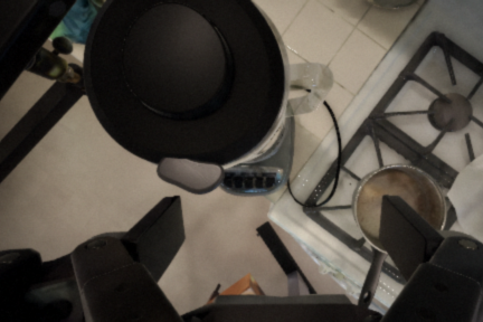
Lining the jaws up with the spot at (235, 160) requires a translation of 33 millimetres left and 5 millimetres up.
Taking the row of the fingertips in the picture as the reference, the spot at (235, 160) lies above it.
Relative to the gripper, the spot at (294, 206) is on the right.
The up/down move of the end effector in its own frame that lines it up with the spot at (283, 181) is 105 millimetres down.
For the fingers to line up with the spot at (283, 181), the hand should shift 3 millimetres right.
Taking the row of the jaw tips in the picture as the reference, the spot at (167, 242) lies below it.
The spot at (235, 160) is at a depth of 203 millimetres.
